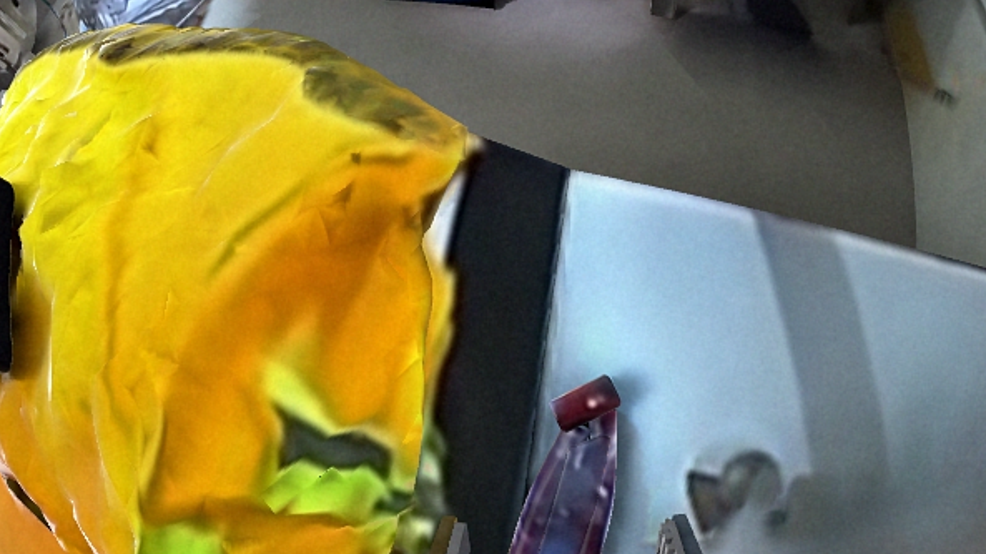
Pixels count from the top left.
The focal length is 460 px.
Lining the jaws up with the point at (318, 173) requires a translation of 8.1 cm to the left and 9.4 cm up.
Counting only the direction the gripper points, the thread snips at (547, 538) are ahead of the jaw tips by 1.8 cm.
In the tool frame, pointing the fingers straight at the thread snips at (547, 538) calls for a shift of 0.5 cm to the left and 1.9 cm down.
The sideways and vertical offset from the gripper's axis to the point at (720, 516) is 5.6 cm to the right and 2.4 cm down.
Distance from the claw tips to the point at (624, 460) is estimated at 4.3 cm.
